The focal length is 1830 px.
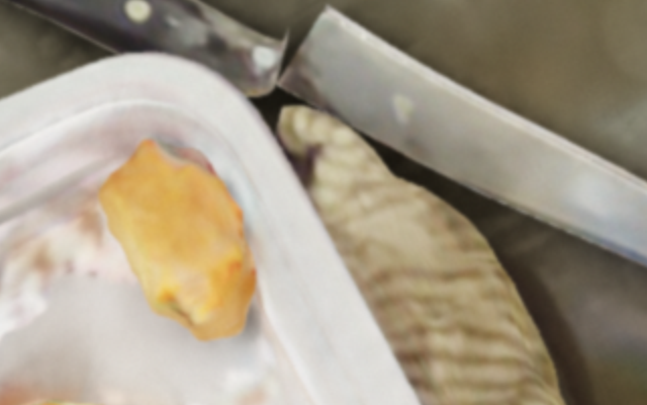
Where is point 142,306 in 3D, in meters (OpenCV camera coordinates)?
(-0.053, 0.030, 0.538)

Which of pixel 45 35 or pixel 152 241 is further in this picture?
pixel 45 35

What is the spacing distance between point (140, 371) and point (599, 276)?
0.14 meters

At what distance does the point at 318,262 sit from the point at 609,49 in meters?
0.12

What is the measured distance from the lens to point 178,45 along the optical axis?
1.746 ft

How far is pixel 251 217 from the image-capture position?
509 millimetres

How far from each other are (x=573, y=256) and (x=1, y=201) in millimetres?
169

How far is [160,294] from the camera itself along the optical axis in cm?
50.5

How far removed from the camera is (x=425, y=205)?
521mm

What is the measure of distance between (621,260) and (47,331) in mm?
171

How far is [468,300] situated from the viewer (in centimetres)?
51.9

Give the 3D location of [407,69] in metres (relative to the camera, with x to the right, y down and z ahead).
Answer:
(0.025, -0.039, 0.542)

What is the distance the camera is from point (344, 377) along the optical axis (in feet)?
1.65

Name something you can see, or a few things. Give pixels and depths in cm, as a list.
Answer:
- black handled kitchen knife [447, 142]: 53.9 cm
- chicken nugget [180, 262]: 50.3 cm

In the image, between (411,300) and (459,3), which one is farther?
(459,3)

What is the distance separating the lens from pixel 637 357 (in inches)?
21.44

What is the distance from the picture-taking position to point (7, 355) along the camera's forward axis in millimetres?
536
